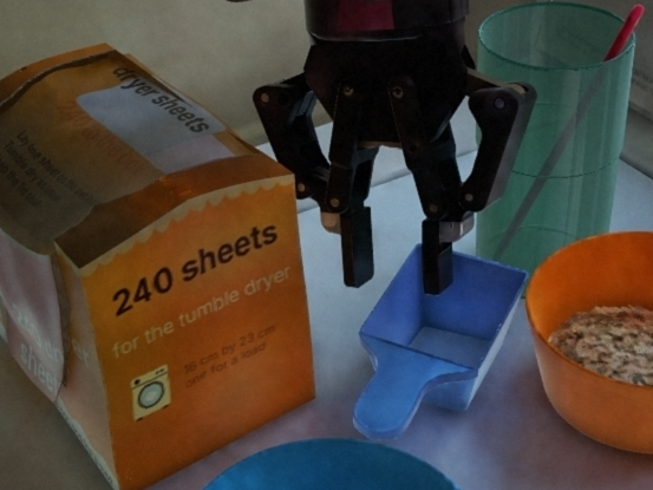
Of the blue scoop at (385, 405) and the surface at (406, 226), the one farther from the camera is the surface at (406, 226).
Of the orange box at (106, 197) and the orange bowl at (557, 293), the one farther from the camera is the orange bowl.
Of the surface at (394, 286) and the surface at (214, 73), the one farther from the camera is the surface at (214, 73).
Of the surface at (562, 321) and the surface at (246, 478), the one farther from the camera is the surface at (562, 321).
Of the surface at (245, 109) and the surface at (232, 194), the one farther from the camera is the surface at (245, 109).
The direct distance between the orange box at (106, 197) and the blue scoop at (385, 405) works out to 152mm.
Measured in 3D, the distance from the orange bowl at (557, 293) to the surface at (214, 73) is 334mm.
